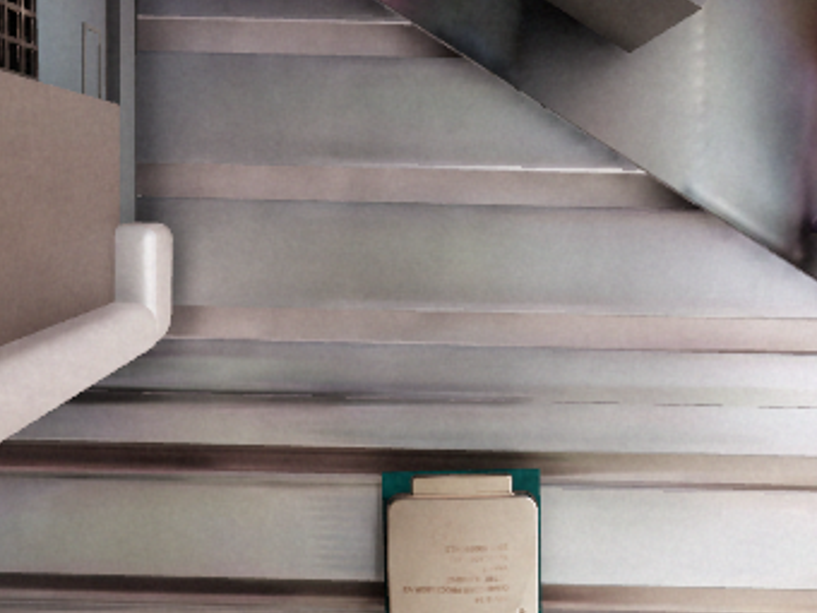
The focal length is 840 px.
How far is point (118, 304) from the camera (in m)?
0.211
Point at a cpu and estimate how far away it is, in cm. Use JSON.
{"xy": [460, 527], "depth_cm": 23.7}
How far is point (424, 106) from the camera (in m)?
0.232
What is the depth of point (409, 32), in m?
0.238
